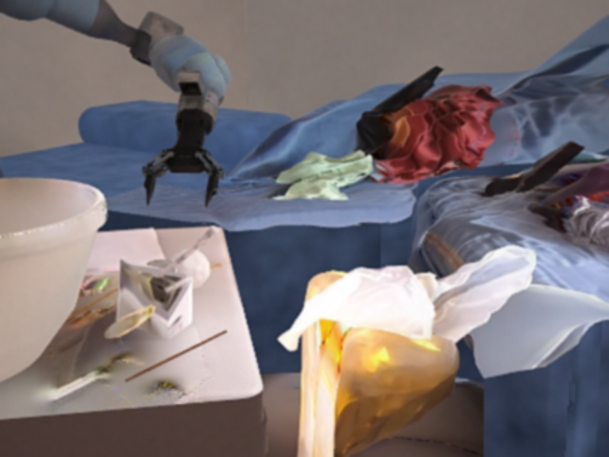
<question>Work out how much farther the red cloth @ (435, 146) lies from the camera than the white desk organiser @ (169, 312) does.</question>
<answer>1.19 m</answer>
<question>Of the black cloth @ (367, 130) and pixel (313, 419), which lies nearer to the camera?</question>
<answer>Pixel (313, 419)</answer>
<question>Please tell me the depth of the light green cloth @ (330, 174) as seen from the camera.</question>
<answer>2.30 m</answer>
